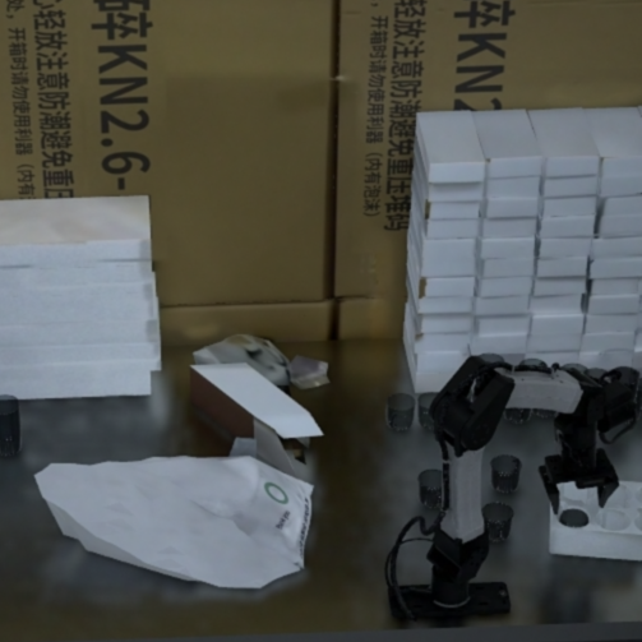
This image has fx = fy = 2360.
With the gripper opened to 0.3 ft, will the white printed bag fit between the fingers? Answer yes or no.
no

